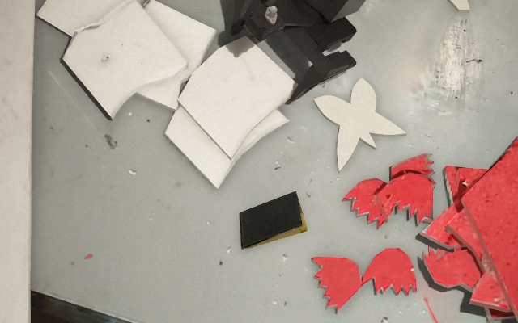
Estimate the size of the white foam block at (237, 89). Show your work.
Physical size ≈ 11.1 cm
Opposite edges: (201, 128), (268, 57)
Apparent size = √((268 − 201)² + (128 − 57)²) = 98 px
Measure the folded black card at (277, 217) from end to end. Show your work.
Physical size ≈ 7.0 cm
Opposite edges: (240, 229), (301, 211)
Apparent size = √((301 − 240)² + (229 − 211)²) = 64 px
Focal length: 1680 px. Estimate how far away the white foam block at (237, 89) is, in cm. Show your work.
Distance = focal length × physical size ÷ apparent size = 1680 × 11.1 ÷ 98 = 190.3 cm
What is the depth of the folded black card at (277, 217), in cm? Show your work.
Distance = focal length × physical size ÷ apparent size = 1680 × 7.0 ÷ 64 = 183.8 cm
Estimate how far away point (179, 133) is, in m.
1.856
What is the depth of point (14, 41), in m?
1.884
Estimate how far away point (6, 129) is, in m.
1.855
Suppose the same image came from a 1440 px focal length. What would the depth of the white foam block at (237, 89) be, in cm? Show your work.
Distance = focal length × physical size ÷ apparent size = 1440 × 11.1 ÷ 98 = 163.1 cm
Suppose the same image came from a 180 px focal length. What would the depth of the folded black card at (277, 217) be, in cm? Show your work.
Distance = focal length × physical size ÷ apparent size = 180 × 7.0 ÷ 64 = 19.7 cm
